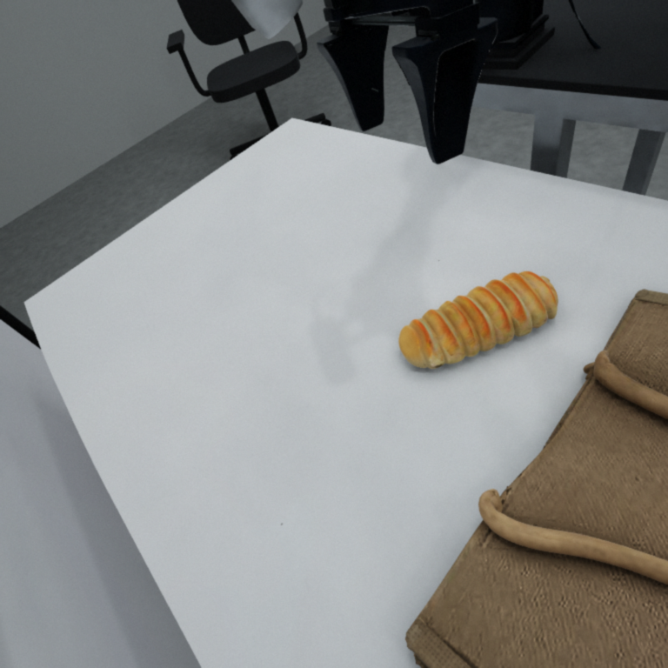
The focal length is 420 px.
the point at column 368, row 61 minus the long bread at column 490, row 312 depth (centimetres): -7.6
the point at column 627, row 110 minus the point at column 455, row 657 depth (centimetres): 23.8
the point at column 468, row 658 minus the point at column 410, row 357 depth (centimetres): -16.5
